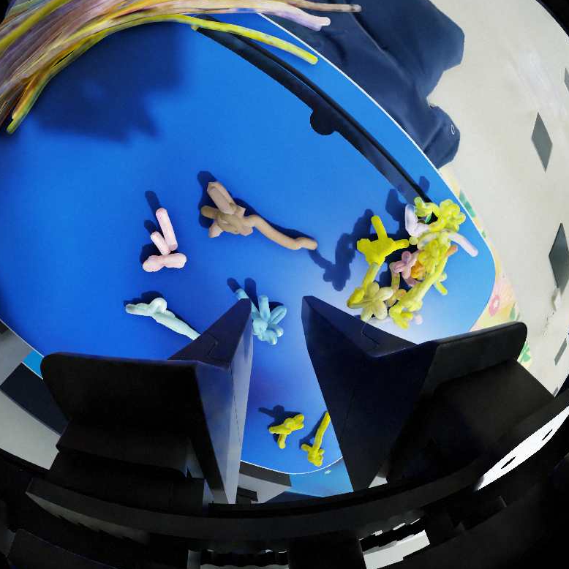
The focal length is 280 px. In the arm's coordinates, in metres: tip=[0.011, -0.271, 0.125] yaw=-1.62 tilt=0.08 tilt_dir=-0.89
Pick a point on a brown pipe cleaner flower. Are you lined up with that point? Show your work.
Brown pipe cleaner flower: pixel (232, 217)
Going straight down, the gripper lands at: (254, 246)
Offset right in the picture: about -0.016 m
Offset up in the picture: about 0.026 m
Picture right, in the arm's axes = (cos(yaw), sin(yaw)) = (cos(-1.62), sin(-1.62)) = (-0.049, -0.999)
Picture up, in the arm's axes = (-sin(yaw), cos(yaw)) = (0.999, -0.049)
Move = offset right * picture right + offset up * picture up = -0.016 * (-0.049, -0.999) + 0.026 * (0.999, -0.049) = (0.027, 0.015) m
New position = tip + move = (0.011, -0.271) + (0.027, 0.015) = (0.038, -0.256) m
Distance to move = sqrt(0.027^2 + 0.015^2) = 0.031 m
Lined up (within 0.02 m)? 0.031 >= 0.02, so no
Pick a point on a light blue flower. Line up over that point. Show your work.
Light blue flower: pixel (265, 325)
Going straight down, the gripper lands at: (254, 246)
Offset right in the picture: about 0.005 m
Offset up in the picture: about -0.060 m
Picture right, in the arm's axes = (cos(yaw), sin(yaw)) = (cos(-1.62), sin(-1.62)) = (-0.049, -0.999)
Picture up, in the arm's axes = (-sin(yaw), cos(yaw)) = (0.999, -0.049)
Move = offset right * picture right + offset up * picture up = 0.005 * (-0.049, -0.999) + (-0.060) * (0.999, -0.049) = (-0.060, -0.002) m
New position = tip + move = (0.011, -0.271) + (-0.060, -0.002) = (-0.049, -0.273) m
Distance to move = sqrt((-0.060)^2 + (-0.002)^2) = 0.060 m
Already lined up (within 0.02 m)? 0.060 >= 0.02, so no
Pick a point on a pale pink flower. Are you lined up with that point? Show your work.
Pale pink flower: pixel (152, 261)
Going straight down, the gripper lands at: (254, 246)
Offset right in the picture: about -0.079 m
Offset up in the picture: about -0.006 m
Picture right, in the arm's axes = (cos(yaw), sin(yaw)) = (cos(-1.62), sin(-1.62)) = (-0.049, -0.999)
Picture up, in the arm's axes = (-sin(yaw), cos(yaw)) = (0.999, -0.049)
Move = offset right * picture right + offset up * picture up = -0.079 * (-0.049, -0.999) + (-0.006) * (0.999, -0.049) = (-0.002, 0.079) m
New position = tip + move = (0.011, -0.271) + (-0.002, 0.079) = (0.009, -0.192) m
Distance to move = sqrt((-0.002)^2 + 0.079^2) = 0.079 m
Lined up (within 0.02 m)? 0.079 >= 0.02, so no
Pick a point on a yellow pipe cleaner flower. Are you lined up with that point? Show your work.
Yellow pipe cleaner flower: pixel (378, 254)
Going straight down, the gripper lands at: (254, 246)
Offset right in the picture: about 0.097 m
Offset up in the picture: about -0.005 m
Picture right, in the arm's axes = (cos(yaw), sin(yaw)) = (cos(-1.62), sin(-1.62)) = (-0.049, -0.999)
Picture up, in the arm's axes = (-sin(yaw), cos(yaw)) = (0.999, -0.049)
Move = offset right * picture right + offset up * picture up = 0.097 * (-0.049, -0.999) + (-0.005) * (0.999, -0.049) = (-0.010, -0.097) m
New position = tip + move = (0.011, -0.271) + (-0.010, -0.097) = (0.001, -0.368) m
Distance to move = sqrt((-0.010)^2 + (-0.097)^2) = 0.098 m
Lined up (within 0.02 m)? 0.098 >= 0.02, so no
